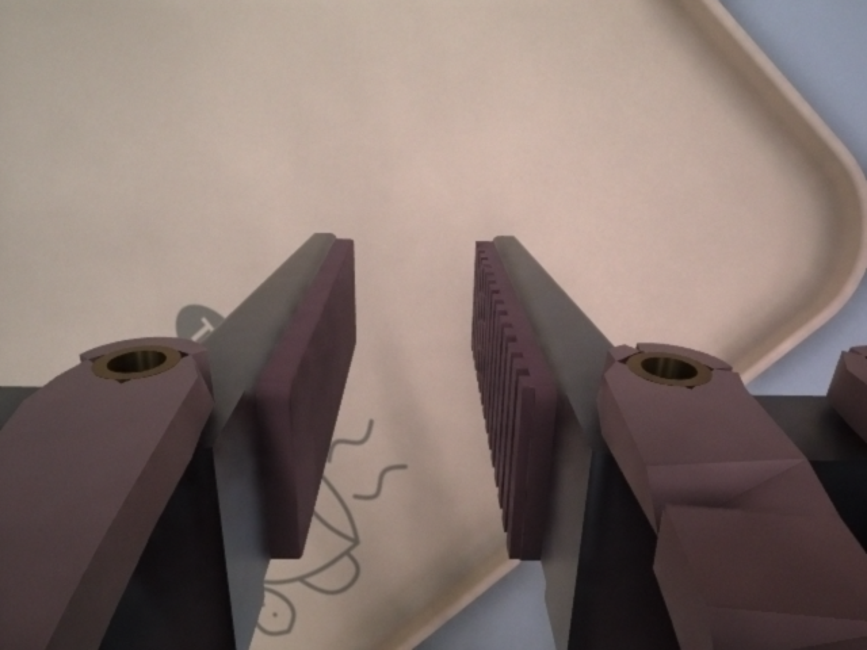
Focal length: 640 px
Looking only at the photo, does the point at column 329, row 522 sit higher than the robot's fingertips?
no
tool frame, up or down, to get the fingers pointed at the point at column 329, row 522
down
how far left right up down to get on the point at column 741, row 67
right by 9 cm, up by 4 cm
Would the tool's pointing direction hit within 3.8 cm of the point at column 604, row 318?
no
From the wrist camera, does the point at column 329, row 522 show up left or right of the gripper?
left
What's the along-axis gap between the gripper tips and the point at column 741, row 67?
around 9 cm
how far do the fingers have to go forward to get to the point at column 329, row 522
around 7 cm
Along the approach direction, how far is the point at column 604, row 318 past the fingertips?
around 8 cm
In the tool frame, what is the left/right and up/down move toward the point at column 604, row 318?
right by 6 cm, down by 3 cm
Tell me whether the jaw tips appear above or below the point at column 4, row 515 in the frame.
above
